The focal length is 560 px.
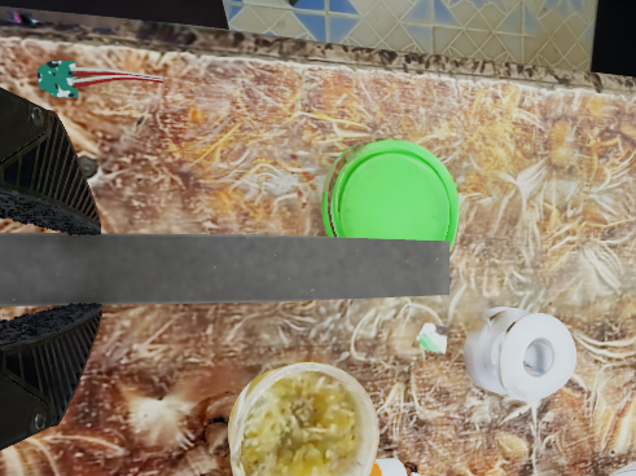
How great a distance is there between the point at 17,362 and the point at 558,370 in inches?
10.67

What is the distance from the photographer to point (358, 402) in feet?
0.88

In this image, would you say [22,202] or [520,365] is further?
[520,365]

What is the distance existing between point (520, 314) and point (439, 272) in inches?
4.94

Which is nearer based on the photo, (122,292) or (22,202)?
(22,202)

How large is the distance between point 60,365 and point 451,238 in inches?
8.31

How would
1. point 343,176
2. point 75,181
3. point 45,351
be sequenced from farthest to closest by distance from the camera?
point 343,176, point 75,181, point 45,351

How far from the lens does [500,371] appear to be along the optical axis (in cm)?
29.0

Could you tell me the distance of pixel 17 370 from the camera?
13.7cm

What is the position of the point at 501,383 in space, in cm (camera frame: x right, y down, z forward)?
(9.9, 7.8, 29.1)

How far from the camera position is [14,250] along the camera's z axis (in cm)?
19.1

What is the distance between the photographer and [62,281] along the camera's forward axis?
0.634ft

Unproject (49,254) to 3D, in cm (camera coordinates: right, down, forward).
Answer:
(-9.2, 0.6, 19.3)

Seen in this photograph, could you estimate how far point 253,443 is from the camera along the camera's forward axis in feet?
0.83

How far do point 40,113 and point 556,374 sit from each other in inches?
10.97

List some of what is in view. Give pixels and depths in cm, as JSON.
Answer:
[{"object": "grey flat metal file", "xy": [399, 265], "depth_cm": 21.6}, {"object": "small green circuit board", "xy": [56, 79], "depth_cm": 24.3}, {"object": "white spool", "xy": [521, 360], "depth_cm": 29.4}]

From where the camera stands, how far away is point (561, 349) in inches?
11.97

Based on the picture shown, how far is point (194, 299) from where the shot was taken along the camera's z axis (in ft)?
0.66
